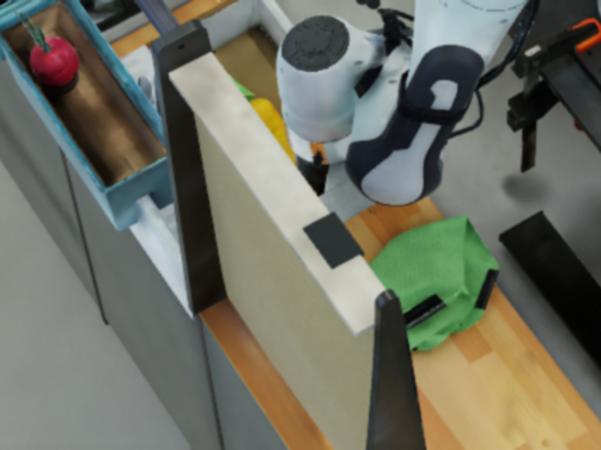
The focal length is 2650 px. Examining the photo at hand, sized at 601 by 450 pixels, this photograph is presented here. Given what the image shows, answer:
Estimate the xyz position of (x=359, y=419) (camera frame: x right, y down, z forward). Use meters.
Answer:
(0.057, 0.188, 2.556)

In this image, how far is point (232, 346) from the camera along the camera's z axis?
284.0cm

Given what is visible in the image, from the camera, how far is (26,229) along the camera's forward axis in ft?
11.77

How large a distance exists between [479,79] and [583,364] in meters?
0.96

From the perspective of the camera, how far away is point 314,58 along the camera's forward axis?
267.4 centimetres

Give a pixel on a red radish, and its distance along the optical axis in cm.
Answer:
(51, 62), 284.1 cm

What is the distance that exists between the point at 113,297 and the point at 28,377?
0.21 meters

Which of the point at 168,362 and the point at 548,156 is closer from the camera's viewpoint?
the point at 168,362

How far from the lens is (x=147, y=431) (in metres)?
3.43

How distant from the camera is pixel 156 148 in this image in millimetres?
2817

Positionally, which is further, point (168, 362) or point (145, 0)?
point (168, 362)

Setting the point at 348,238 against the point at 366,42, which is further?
the point at 366,42

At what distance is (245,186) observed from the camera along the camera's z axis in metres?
2.50

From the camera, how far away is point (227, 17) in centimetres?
309.0

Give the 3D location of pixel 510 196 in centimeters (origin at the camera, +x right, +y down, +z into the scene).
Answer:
(28.3, -3.9, 357.2)

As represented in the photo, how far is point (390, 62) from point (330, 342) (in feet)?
1.13

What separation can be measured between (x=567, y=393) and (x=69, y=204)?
30.54 inches

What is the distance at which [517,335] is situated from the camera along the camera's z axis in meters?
2.83
